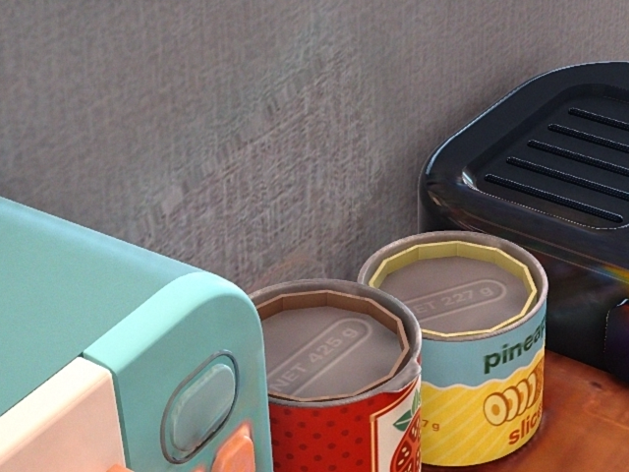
depth from camera for pixel x=569, y=108 -> Roughly 757 millimetres
Less than 400 millimetres from the camera: is that where pixel x=320, y=180 is? (yes/no) -> No
Check: pixel x=497, y=136 nearer than 300 millimetres to camera? (yes/no) -> No
Estimate the camera's range to pixel x=406, y=415. -> Roughly 555 millimetres
In this picture, how far from the camera is pixel x=341, y=343? -> Roughly 570 millimetres
Give the depth of pixel x=92, y=58 relative to the camera. -> Roughly 564 millimetres
At what distance from the camera does pixel x=546, y=212 appear? -> Roughly 690 millimetres
